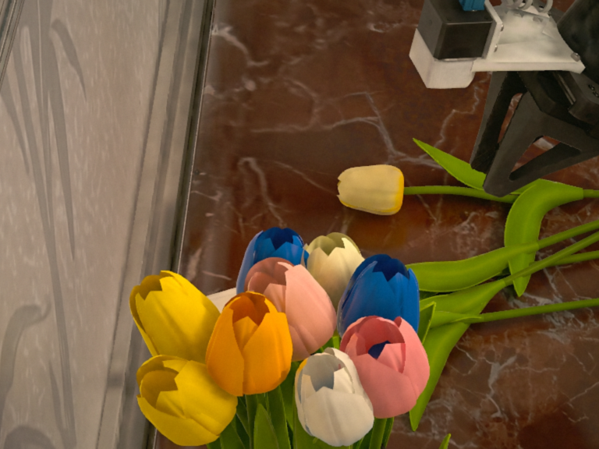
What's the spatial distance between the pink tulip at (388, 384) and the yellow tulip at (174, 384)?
My estimate is 3.7 in.
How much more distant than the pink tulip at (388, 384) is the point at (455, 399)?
The point at (455, 399) sits 14.9 in further back.
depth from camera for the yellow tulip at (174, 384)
Maybe 28.0 in.
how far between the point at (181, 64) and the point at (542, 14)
My estimate is 19.1 in.
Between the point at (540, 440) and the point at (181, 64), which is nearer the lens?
The point at (540, 440) is closer to the camera.
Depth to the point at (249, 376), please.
Approximately 26.9 in.
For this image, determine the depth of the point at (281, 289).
The depth is 27.7 in.
